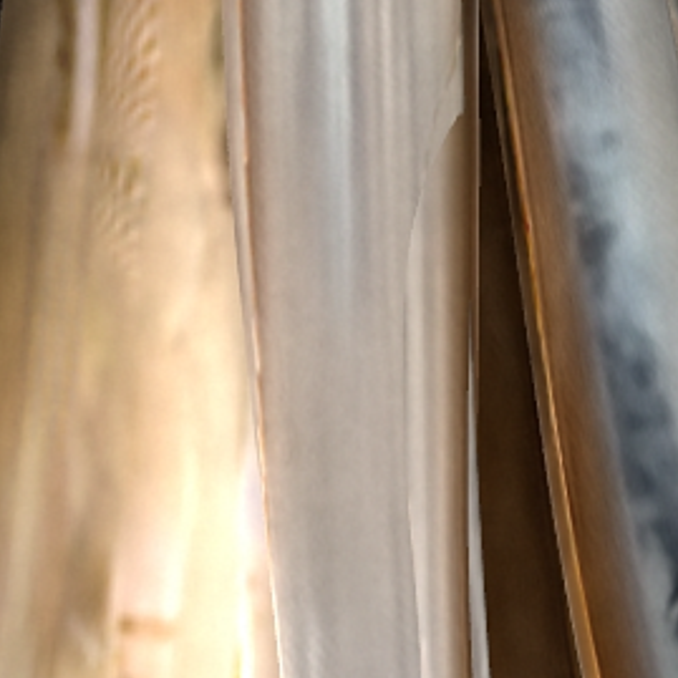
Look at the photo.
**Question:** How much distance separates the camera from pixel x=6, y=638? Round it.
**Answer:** It's 0.16m away.

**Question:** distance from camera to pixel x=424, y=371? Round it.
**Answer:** Pixel x=424, y=371 sits about 0.14m away.

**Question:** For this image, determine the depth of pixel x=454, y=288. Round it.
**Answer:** 0.14m, roughly.

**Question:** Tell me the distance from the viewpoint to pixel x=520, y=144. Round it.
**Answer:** Its depth is about 0.15m.

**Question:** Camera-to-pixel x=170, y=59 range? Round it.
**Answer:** Pixel x=170, y=59 sits about 0.16m away.

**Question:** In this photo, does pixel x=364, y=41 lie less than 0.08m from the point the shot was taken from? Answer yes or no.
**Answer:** No

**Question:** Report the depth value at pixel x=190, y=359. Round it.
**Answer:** Roughly 0.15m from the viewpoint.

